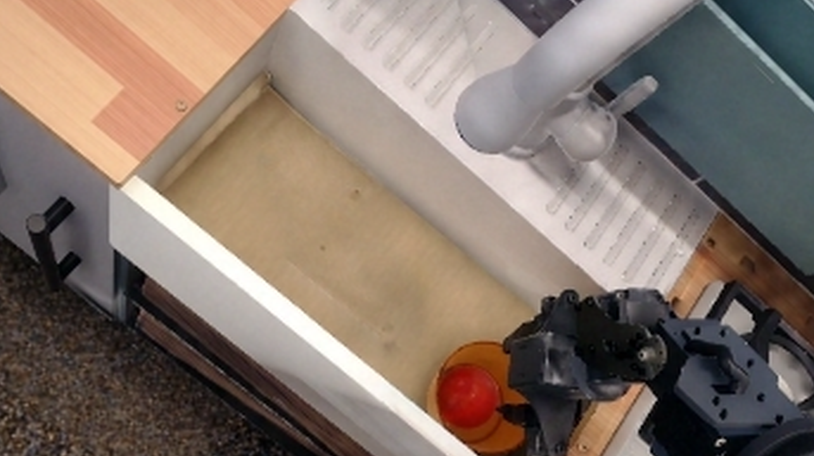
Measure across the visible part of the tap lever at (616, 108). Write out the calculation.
Physical size ~ 6.9 cm
Endpoints: (569, 158), (647, 76)
Size in pixels = sqrt((647 - 569)**2 + (158 - 76)**2) = 113 px
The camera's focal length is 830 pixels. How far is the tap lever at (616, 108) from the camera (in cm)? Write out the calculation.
Depth = focal length * physical size / size in pixels = 830 * 6.9 / 113 = 50.7 cm
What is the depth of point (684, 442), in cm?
32.9
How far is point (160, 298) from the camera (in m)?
0.768
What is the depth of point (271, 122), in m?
0.620
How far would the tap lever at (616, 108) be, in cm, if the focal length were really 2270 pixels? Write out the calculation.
Depth = focal length * physical size / size in pixels = 2270 * 6.9 / 113 = 138.6 cm
